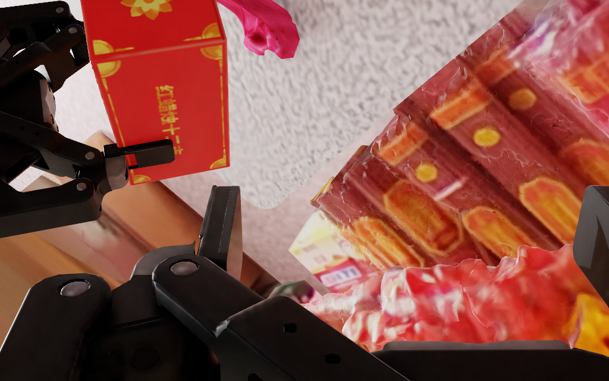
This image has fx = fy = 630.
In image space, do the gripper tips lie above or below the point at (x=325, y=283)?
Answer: Above
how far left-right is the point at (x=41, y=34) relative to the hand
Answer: Left 194 mm
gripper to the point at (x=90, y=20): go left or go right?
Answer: Left
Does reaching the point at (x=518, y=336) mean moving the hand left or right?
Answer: Right
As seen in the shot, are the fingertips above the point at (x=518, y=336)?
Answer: Yes
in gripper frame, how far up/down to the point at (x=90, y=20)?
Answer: Up 22 mm
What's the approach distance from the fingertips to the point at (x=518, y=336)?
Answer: 285 mm
